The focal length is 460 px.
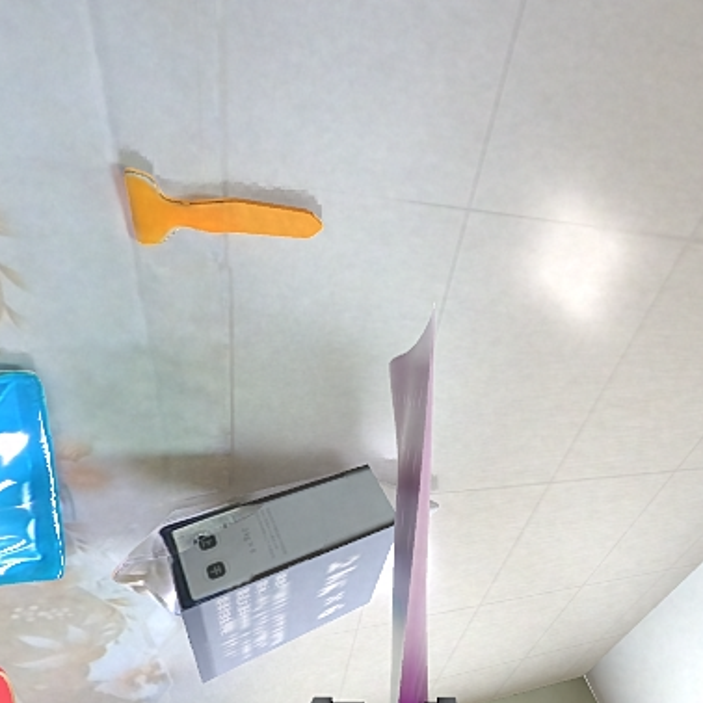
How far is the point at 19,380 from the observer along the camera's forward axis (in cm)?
49.4

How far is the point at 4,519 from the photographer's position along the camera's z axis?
0.575 meters

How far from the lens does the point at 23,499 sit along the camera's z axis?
0.570 metres

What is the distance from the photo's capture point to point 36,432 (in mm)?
526

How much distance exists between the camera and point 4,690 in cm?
36.8

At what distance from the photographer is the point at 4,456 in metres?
0.527

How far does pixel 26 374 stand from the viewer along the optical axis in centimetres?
49.6
